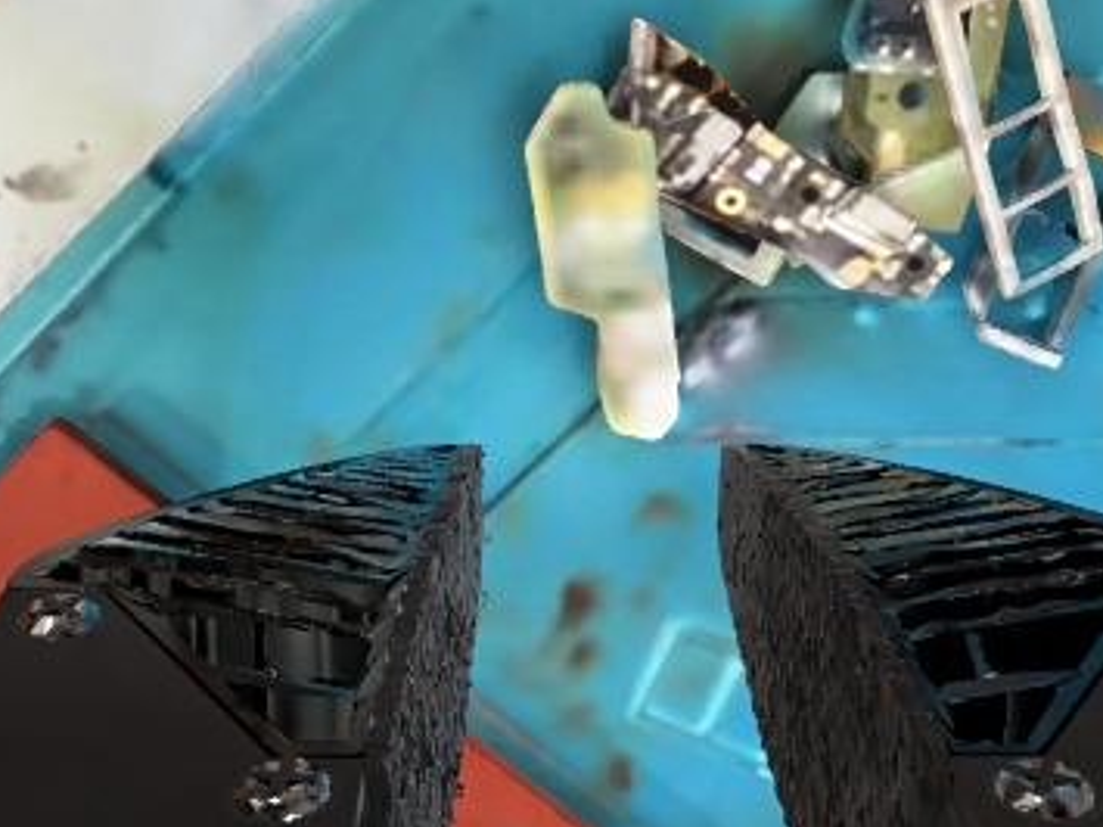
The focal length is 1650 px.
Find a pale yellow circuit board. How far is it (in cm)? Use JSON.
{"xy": [594, 166], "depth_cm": 19.1}
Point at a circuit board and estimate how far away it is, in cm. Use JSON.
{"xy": [859, 253], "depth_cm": 19.4}
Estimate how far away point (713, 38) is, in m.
0.197
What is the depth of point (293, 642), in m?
0.098
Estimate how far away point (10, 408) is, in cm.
20.3
